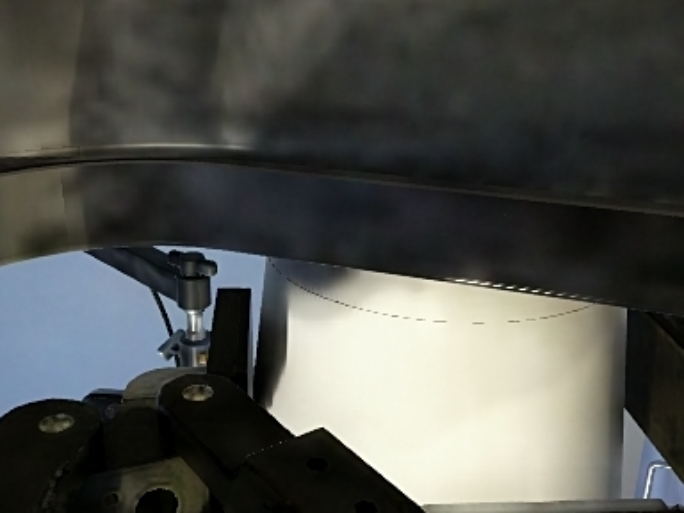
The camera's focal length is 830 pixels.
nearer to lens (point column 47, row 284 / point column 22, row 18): point column 22, row 18
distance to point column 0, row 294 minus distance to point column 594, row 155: 1.633 metres
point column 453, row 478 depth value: 0.123 metres
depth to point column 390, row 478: 0.125 metres
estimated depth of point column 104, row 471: 0.107 metres
